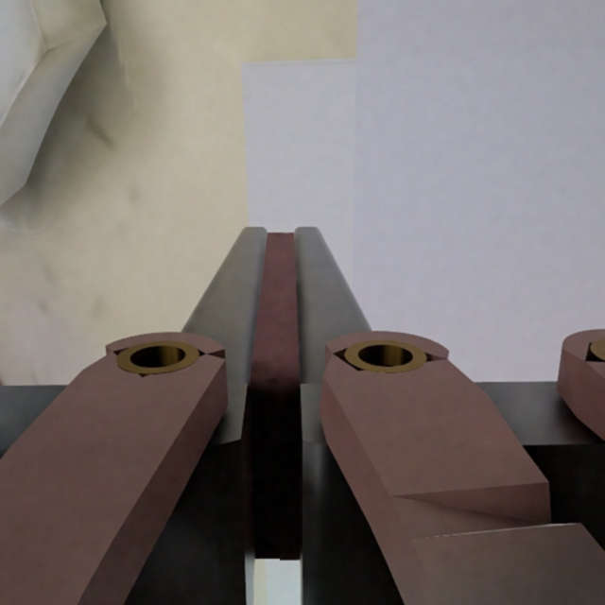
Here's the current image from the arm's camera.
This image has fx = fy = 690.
Operator: How far back from the lens is the point at (252, 447)? A rough figure will do.
Robot: It's roughly 0.06 metres from the lens.
Operator: Which is farther away in this picture, the point at (226, 309) or the point at (53, 79)?
Robot: Probably the point at (53, 79).
Operator: Tell me the distance between the point at (100, 554) and the point at (299, 388). A rough figure will do.
Robot: I'd say 0.03 metres.
